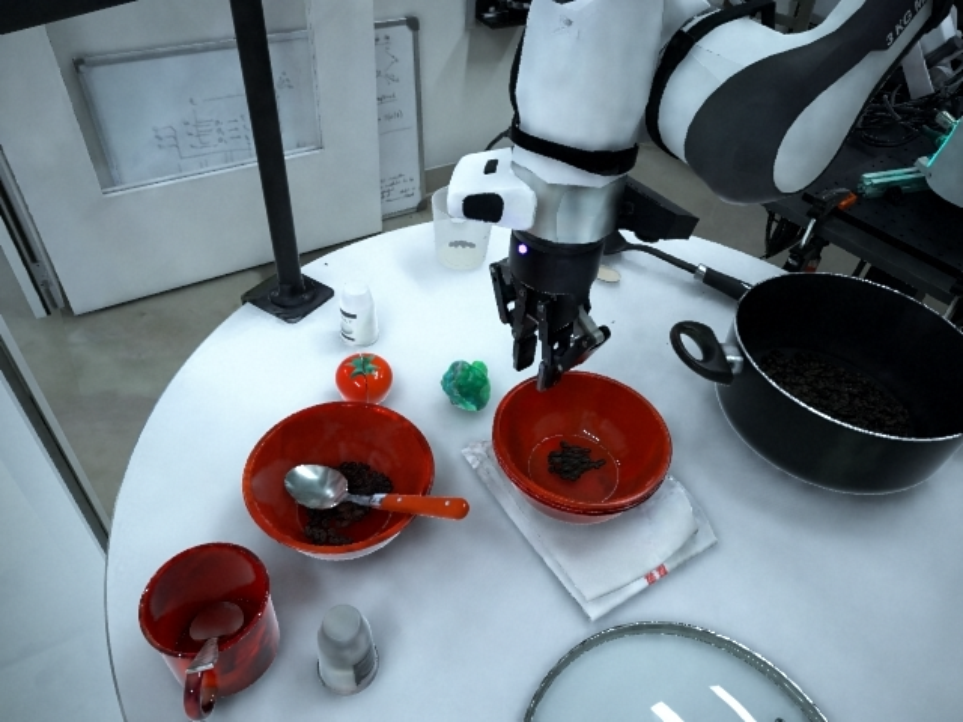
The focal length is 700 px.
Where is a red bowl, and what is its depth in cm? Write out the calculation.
Position in the image: (530, 412)
Edge pixels: (493, 439), (670, 439)
Apparent size = 670 - 493 = 177 px
Actual size: about 16.1 cm
Distance from the camera = focal length * actual size / apparent size = 700 * 16.1 / 177 = 63.7 cm
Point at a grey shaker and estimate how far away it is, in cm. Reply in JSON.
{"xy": [340, 658], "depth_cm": 48.9}
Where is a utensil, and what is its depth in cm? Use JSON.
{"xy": [215, 615], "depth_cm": 54.8}
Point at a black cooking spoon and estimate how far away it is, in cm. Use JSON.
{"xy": [729, 282], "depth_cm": 88.8}
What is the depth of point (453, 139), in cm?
235.2
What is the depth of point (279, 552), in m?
0.603
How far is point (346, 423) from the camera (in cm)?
66.1
